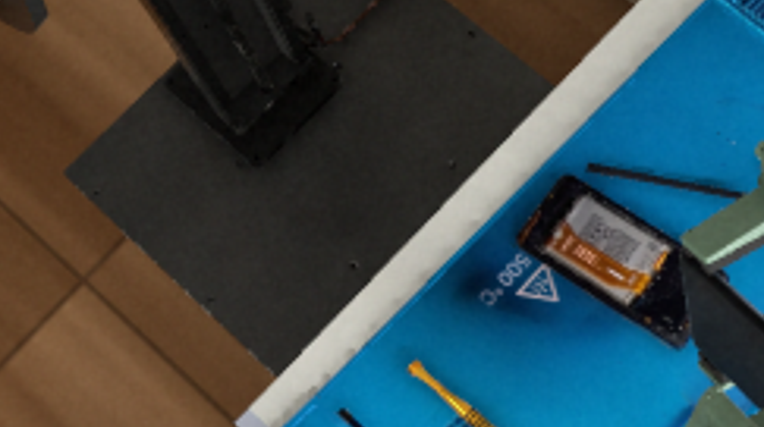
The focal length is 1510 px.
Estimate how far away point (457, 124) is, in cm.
201.7
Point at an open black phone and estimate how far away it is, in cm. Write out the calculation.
Location: (583, 221)
Edges: (597, 297), (647, 220)
Size in pixels = sqrt((647 - 597)^2 + (297 - 220)^2) = 92 px
True size: about 7.7 cm
Distance = focal length * true size / size in pixels = 1510 * 7.7 / 92 = 126.4 cm
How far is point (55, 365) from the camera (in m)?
2.344
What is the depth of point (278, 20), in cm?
188.7
